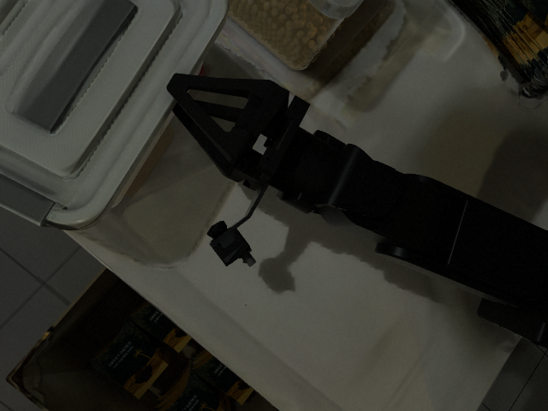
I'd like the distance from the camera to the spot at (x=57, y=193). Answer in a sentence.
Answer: It's about 28.5 centimetres away.
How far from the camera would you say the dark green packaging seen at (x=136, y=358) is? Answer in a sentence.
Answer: It's about 92.6 centimetres away.
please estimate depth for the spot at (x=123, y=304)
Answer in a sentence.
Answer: The camera is 109.0 centimetres from the spot at (x=123, y=304).
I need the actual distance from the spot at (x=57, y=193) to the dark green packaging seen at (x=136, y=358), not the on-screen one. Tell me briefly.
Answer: About 77.4 centimetres, straight-line.
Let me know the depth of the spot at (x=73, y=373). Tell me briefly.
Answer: Close to 86.4 centimetres.
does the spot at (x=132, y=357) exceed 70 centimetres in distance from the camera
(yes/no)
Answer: Yes.
